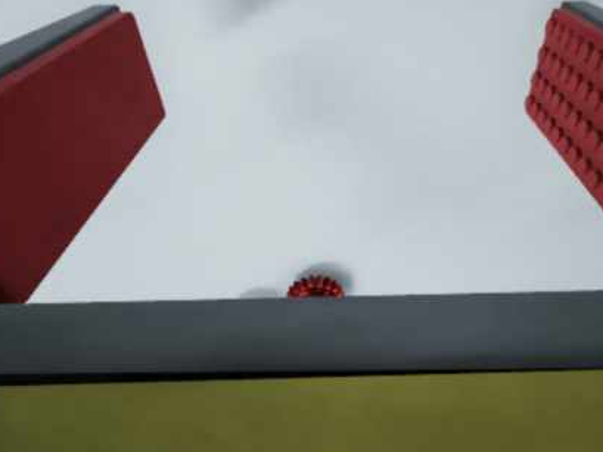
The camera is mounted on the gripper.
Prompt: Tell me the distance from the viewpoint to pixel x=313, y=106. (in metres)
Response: 0.130 metres

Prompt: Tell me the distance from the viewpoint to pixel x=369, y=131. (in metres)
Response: 0.134 metres

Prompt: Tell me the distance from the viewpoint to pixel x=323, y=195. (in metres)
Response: 0.150 metres

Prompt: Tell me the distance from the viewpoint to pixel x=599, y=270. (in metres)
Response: 0.172 metres

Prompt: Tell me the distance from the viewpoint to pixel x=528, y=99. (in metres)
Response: 0.085 metres

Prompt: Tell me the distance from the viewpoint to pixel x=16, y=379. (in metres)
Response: 0.023 metres

